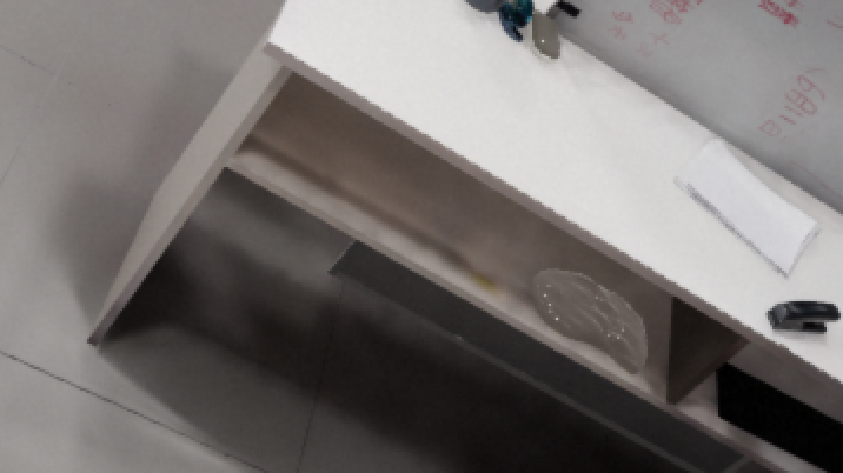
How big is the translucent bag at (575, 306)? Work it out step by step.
Real span ≈ 21.4 cm
Opposite edges: (532, 282), (647, 346)
Span in pixels = √((647 − 532)² + (346 − 282)²) = 132 px
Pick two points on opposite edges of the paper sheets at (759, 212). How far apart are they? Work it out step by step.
Real span ≈ 19.8 cm
Opposite edges: (704, 165), (799, 246)
Span in pixels = √((799 − 704)² + (246 − 165)²) = 125 px
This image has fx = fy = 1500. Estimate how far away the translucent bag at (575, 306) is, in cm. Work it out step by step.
Depth = focal length × real span / span in pixels = 1500 × 21.4 / 132 = 243.2 cm
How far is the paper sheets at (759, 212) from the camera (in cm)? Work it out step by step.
Depth = focal length × real span / span in pixels = 1500 × 19.8 / 125 = 237.6 cm
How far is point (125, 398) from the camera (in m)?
2.31
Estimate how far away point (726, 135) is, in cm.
241.9
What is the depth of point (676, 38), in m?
2.31
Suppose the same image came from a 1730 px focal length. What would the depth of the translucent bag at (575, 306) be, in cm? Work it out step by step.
Depth = focal length × real span / span in pixels = 1730 × 21.4 / 132 = 280.5 cm
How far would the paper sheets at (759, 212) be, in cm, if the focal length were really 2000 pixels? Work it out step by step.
Depth = focal length × real span / span in pixels = 2000 × 19.8 / 125 = 316.8 cm
